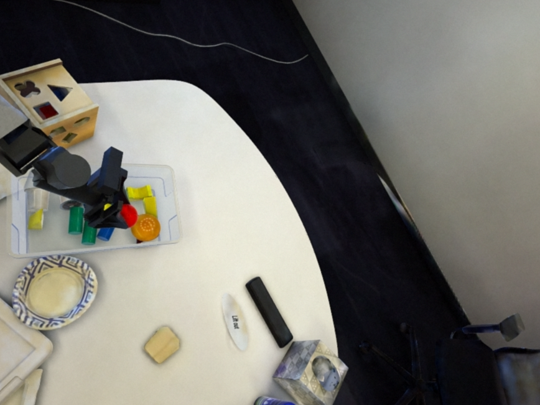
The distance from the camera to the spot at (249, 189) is 1096 mm.
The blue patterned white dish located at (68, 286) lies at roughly 758 mm from the camera.
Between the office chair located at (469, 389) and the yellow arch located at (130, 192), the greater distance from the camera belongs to the office chair.
